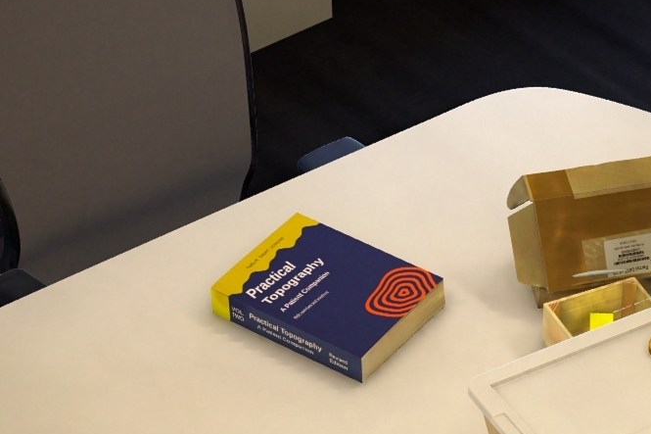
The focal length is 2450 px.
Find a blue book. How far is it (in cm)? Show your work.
Position in the image: (320, 271)
Edge pixels: (245, 256), (413, 335)
Apparent size = √((413 − 245)² + (335 − 256)²) = 186 px
True size ≈ 24.9 cm
Depth = focal length × true size / apparent size = 2450 × 24.9 / 186 = 328.0 cm
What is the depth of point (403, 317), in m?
3.104
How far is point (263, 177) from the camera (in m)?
4.657
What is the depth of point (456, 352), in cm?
311.9
